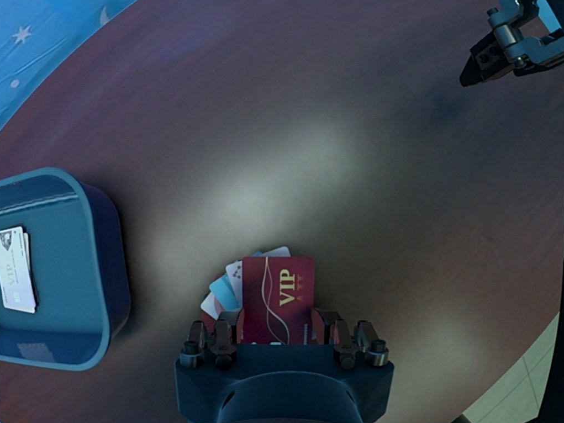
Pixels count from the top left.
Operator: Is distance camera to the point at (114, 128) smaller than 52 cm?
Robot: Yep
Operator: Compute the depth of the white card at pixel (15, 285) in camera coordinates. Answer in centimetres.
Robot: 24.0 cm
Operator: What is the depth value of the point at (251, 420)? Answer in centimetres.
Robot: 4.6 cm
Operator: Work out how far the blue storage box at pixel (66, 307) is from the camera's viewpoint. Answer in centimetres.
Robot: 24.9 cm
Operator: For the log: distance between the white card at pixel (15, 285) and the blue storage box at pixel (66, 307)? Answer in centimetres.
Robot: 7.1 cm
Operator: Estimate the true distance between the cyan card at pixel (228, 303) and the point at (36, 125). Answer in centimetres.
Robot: 28.1 cm
